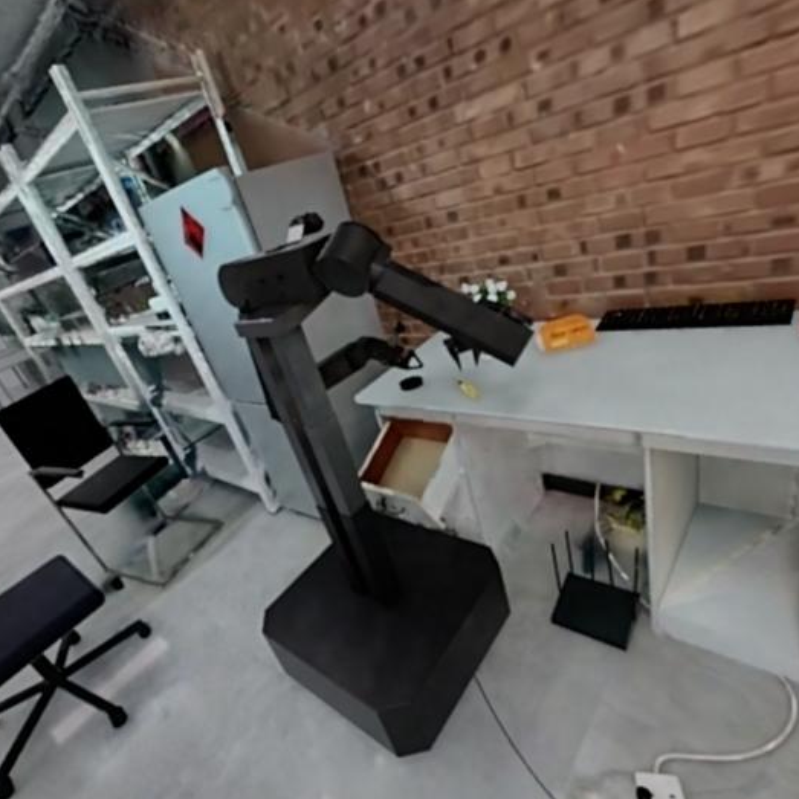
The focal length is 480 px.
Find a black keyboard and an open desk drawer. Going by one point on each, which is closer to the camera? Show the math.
Black keyboard: pixel (753, 317), depth ≈ 124.5 cm
Open desk drawer: pixel (391, 475), depth ≈ 167.5 cm
Comparison: 124.5 < 167.5
Closer to the camera: black keyboard
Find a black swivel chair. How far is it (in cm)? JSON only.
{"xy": [42, 622], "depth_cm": 155.1}
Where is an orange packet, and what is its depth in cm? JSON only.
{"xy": [566, 330], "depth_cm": 143.4}
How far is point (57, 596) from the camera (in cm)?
165.3
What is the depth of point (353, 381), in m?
2.066
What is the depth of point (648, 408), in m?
1.073
